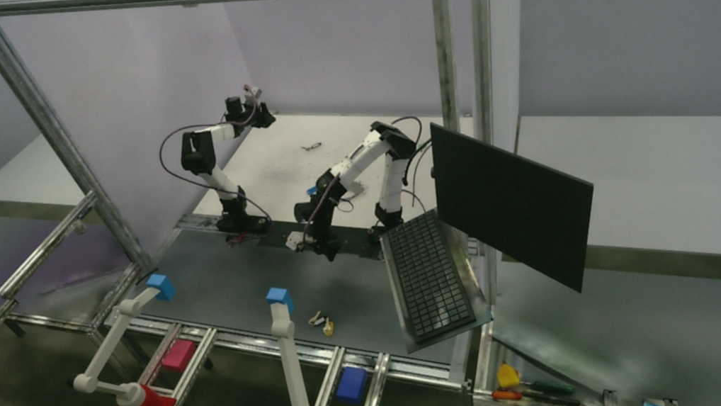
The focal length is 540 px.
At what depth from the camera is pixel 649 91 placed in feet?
6.846

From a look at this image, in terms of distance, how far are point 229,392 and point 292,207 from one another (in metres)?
0.945

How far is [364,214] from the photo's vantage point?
1978 millimetres

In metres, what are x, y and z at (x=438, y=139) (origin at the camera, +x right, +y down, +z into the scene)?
(0.154, -0.126, 1.063)

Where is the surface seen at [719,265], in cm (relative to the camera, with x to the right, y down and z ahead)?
(162.2, 28.1, 242.5)

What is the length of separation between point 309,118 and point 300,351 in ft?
4.189

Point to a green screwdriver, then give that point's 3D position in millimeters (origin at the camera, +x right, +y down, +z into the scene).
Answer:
(567, 387), at (524, 468, 1360)

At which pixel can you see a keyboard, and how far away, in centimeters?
(431, 280), 120.2 centimeters

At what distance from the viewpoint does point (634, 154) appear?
1.966 metres

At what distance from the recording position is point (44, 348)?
279.8cm

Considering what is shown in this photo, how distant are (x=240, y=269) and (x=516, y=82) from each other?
1235 millimetres

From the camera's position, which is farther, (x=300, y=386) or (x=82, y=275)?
(x=82, y=275)

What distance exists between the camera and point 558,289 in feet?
5.275

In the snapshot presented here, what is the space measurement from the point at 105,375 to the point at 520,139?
87.00 inches

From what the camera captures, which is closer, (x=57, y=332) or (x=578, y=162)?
(x=578, y=162)

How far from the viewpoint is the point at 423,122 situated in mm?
2349

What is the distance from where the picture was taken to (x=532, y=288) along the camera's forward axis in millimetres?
1628

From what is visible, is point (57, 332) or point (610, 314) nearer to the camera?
point (610, 314)

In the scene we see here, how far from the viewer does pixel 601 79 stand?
2.103m
